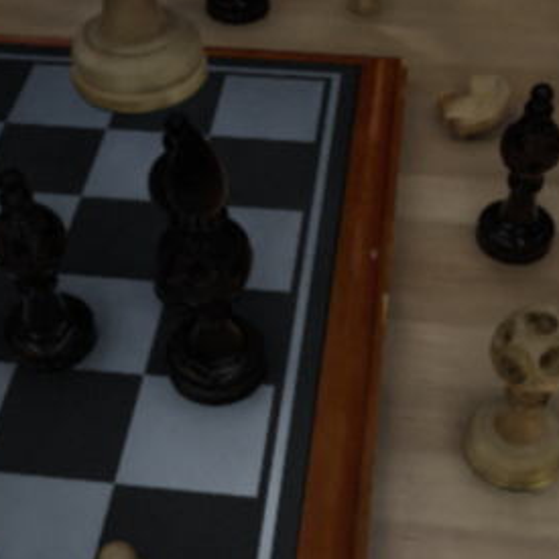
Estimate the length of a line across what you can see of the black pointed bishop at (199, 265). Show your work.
Actual size ≈ 2.6 cm
Endpoints: (158, 271), (253, 259)
Apparent size = sqrt((253 - 158)^2 + (271 - 259)^2) = 96 px
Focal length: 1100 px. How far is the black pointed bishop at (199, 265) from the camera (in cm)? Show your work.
Distance from the camera = focal length * actual size / apparent size = 1100 * 2.6 / 96 = 29.8 cm
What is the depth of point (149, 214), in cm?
38.2
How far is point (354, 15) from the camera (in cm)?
50.8
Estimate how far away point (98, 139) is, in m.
0.412
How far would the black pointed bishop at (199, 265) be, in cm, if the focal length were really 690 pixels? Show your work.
Distance from the camera = focal length * actual size / apparent size = 690 * 2.6 / 96 = 18.7 cm
